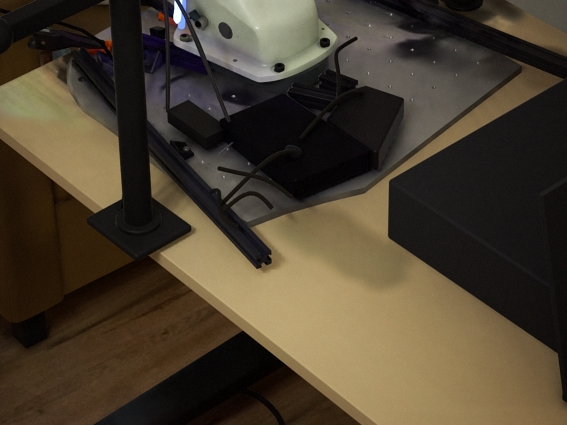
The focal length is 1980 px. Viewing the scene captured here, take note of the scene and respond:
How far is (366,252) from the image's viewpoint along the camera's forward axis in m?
2.30

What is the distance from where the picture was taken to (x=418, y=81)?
254.8 cm

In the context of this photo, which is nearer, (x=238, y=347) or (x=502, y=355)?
(x=502, y=355)

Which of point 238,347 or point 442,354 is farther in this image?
point 238,347

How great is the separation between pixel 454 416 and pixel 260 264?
308 millimetres

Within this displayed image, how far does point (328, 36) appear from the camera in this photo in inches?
100.71

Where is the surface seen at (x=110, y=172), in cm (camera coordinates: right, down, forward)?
(-21.2, -4.9, 243.1)

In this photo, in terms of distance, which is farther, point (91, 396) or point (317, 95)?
point (91, 396)

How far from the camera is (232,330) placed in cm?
329.5

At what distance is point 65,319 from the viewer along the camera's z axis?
3.32 metres

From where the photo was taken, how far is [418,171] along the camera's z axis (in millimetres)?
2271

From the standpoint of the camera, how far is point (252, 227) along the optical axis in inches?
92.19

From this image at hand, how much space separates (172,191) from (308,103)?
22.0 cm

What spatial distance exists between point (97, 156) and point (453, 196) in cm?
48.1

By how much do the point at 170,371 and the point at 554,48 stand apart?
94.0cm

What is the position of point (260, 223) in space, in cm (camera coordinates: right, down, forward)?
(-2.8, 1.3, 234.5)

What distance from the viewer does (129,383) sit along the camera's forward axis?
10.498 ft
